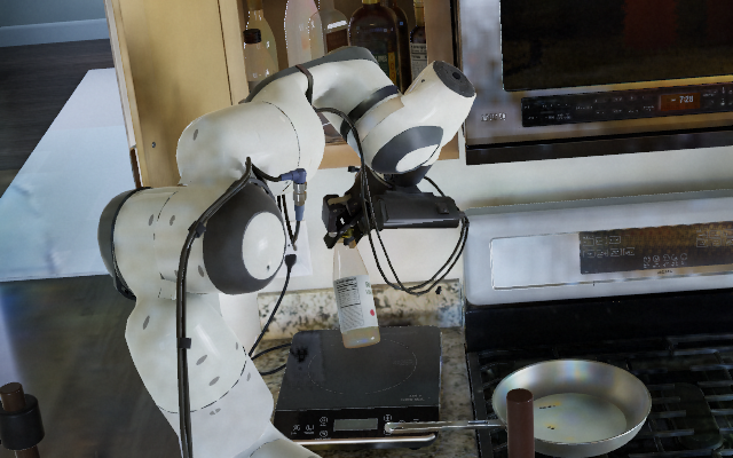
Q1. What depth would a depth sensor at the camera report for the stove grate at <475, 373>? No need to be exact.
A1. The stove grate at <475, 373> sits about 2.3m away.

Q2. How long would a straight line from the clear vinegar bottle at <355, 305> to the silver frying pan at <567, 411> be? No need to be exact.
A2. That's roughly 0.6m.

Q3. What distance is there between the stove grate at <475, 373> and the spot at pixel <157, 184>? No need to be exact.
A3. ~0.8m

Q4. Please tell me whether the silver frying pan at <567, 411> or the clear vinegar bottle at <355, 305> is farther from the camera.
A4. The silver frying pan lies farther out.

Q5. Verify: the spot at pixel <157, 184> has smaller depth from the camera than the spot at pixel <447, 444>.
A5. Yes

